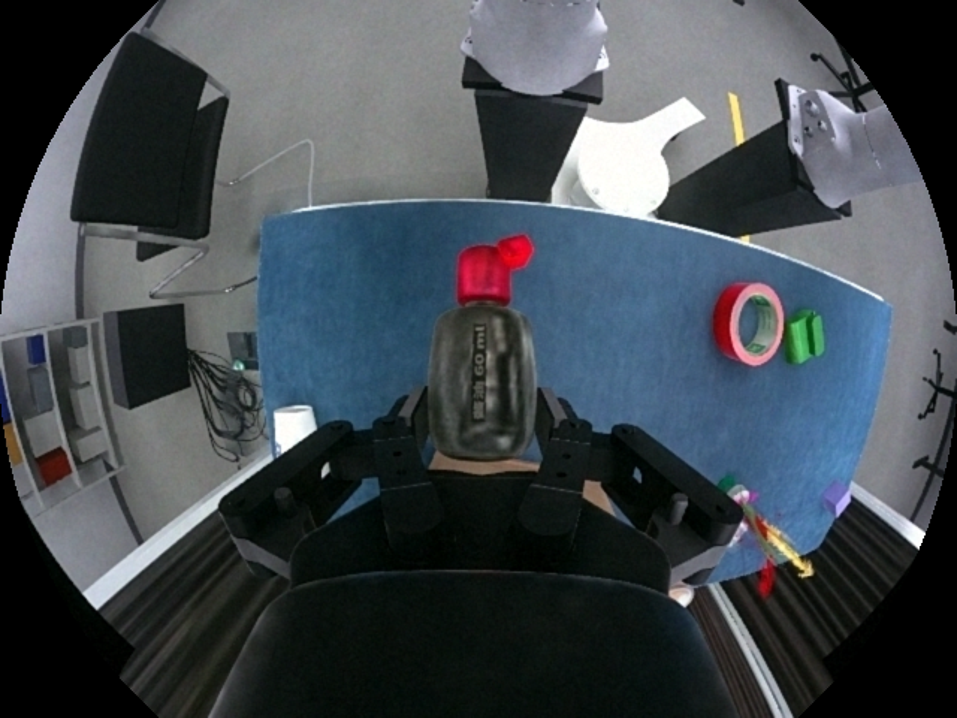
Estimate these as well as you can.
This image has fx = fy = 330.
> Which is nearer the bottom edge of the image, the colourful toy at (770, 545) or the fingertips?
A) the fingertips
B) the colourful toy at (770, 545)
B)
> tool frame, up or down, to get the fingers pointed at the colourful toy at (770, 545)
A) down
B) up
A)
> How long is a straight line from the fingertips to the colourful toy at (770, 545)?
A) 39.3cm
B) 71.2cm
A)
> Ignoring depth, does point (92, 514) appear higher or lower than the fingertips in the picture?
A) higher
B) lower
B)
